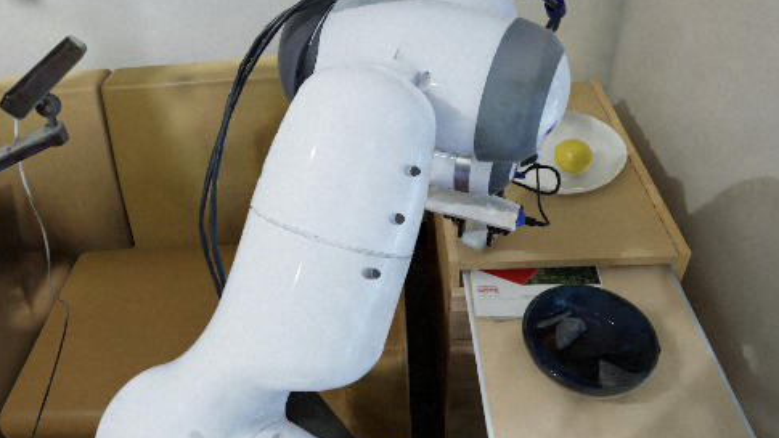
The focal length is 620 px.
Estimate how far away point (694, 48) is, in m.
1.18
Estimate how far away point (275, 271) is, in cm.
36.2
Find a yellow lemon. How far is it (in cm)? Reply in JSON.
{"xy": [574, 159], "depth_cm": 116.1}
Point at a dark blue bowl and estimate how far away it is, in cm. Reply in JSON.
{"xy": [566, 296], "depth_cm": 98.8}
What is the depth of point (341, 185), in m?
0.35
